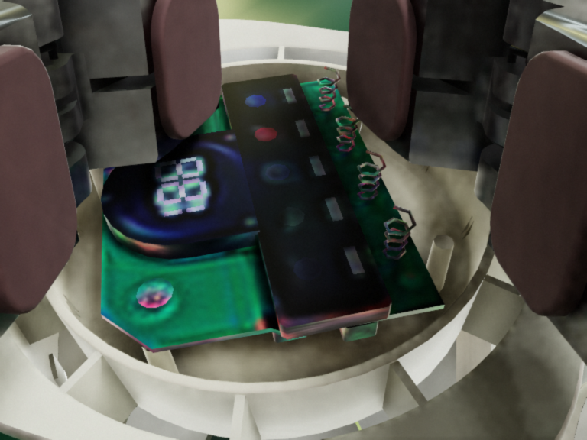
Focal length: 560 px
camera range to the spot at pixel x=443, y=67 - 0.103 m.
Euclidean the spot at pixel x=434, y=108–the circuit board @ x=197, y=263 - 0.058 m.
additional distance the spot at pixel x=370, y=419 beyond the spot at pixel x=167, y=121 - 0.060 m.
the spot at pixel x=364, y=433 distance from lens - 0.091 m.
the circuit board @ x=197, y=263 z-depth - 0.119 m.
range the spot at pixel x=400, y=357 to the spot at pixel x=443, y=67 - 0.054 m.
estimated depth of the spot at pixel x=400, y=357 - 0.100 m.
